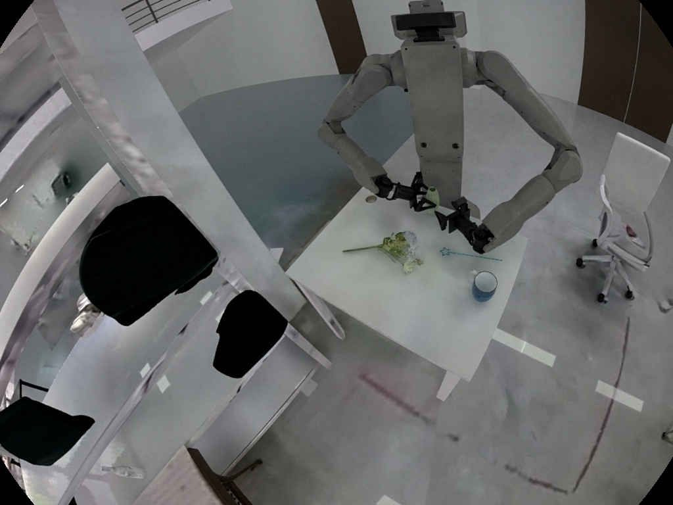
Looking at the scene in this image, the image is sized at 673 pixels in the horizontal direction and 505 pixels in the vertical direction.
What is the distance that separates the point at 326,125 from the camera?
1.171m

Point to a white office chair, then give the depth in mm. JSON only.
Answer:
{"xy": [620, 185], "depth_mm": 1054}

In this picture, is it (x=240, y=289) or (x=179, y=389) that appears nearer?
(x=240, y=289)

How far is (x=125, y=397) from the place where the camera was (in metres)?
0.606

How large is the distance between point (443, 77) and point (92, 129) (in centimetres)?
127.8

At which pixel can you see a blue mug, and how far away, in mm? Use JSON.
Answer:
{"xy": [481, 294], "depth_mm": 740}

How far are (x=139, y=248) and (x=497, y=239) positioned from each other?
0.978 metres

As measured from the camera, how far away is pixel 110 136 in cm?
38.2

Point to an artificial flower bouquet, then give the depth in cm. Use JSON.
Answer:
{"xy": [409, 267], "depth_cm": 93.9}

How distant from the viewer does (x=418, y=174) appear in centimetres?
96.3

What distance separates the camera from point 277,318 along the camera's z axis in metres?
0.857

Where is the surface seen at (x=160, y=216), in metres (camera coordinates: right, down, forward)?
(-0.371, -0.077, 0.487)

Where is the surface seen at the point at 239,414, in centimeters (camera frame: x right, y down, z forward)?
(-57.9, 96.8, 135.1)

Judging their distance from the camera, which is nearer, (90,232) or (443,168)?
(90,232)

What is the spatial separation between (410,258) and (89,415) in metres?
1.359

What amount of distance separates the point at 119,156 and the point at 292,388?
139.2 cm

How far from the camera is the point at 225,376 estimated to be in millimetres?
1028

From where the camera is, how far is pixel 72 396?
65.1cm

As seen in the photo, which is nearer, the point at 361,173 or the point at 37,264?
the point at 37,264

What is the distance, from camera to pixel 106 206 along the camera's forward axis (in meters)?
0.454
